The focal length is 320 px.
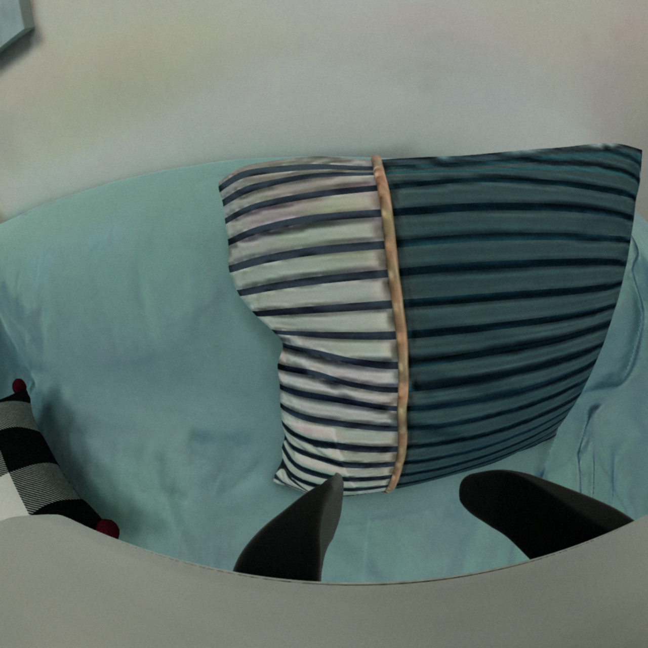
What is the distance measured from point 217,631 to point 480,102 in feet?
2.342

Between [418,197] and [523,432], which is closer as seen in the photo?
[418,197]

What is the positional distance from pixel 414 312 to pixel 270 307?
0.145 metres

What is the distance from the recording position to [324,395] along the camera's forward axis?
324 millimetres

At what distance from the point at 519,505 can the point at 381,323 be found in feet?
0.665

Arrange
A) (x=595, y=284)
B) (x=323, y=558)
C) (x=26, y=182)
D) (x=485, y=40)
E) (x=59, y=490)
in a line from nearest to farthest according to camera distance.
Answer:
(x=323, y=558) < (x=595, y=284) < (x=59, y=490) < (x=485, y=40) < (x=26, y=182)

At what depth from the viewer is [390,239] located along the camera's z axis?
25.2 centimetres

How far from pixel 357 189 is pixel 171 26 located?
0.515 meters

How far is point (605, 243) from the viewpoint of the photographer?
225mm

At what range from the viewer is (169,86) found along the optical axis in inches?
17.19

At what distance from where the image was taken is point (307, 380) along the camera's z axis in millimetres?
331

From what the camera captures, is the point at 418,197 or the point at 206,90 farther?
the point at 206,90

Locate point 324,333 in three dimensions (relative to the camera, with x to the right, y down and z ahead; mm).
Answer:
(0, 9, 305)

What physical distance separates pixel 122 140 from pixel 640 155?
87.1cm

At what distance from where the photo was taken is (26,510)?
0.222 m

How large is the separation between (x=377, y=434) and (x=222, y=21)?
2.215 ft

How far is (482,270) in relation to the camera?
246 millimetres

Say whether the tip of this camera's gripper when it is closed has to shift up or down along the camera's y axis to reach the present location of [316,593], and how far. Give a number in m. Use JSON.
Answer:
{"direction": "up", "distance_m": 0.035}

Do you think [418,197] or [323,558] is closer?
[323,558]

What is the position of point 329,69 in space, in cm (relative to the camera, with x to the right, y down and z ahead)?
(1.0, -44.9, 43.7)

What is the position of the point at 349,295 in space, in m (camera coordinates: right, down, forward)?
(0.022, -0.025, 0.280)

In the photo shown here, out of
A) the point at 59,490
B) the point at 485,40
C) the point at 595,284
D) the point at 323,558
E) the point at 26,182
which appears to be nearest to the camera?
the point at 323,558

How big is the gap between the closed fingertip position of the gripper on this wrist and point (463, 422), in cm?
19.7

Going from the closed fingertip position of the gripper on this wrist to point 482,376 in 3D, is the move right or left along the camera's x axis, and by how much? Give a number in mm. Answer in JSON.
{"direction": "right", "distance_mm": 114}

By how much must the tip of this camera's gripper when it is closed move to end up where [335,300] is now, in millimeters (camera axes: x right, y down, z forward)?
(-28, -99, 148)

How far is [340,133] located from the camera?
53.8 cm

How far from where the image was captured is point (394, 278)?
0.258 m
